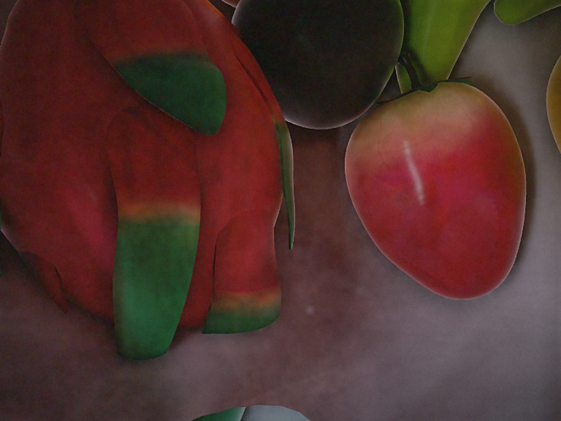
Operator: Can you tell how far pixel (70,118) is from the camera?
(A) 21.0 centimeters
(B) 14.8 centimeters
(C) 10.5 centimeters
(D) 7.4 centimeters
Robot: (B) 14.8 centimeters
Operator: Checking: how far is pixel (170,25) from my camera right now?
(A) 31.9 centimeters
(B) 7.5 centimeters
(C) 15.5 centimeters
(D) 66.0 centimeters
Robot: (C) 15.5 centimeters
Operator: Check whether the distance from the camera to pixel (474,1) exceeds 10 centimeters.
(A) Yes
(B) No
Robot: (A) Yes
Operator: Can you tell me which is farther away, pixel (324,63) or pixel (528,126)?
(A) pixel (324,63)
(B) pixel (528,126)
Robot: (B) pixel (528,126)
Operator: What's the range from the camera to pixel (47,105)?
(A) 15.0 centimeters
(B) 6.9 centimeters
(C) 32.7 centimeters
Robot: (A) 15.0 centimeters
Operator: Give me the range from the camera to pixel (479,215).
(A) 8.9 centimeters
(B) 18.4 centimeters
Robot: (B) 18.4 centimeters
